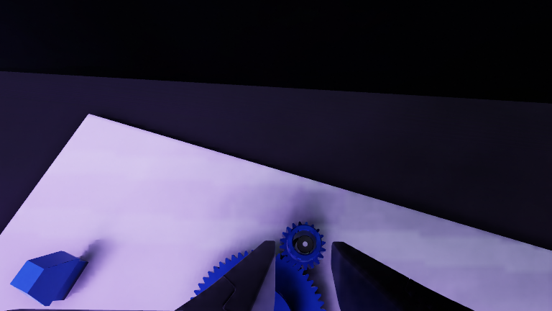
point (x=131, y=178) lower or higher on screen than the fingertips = higher
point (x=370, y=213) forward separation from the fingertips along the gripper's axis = 2 inches
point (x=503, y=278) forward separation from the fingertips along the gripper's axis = 1 inch
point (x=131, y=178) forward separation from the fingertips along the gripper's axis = 2 inches
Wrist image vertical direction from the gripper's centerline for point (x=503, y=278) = down
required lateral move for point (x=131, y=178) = left
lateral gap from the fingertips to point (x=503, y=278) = right: 4 inches
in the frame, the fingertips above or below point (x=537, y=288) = above
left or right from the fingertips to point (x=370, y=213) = right
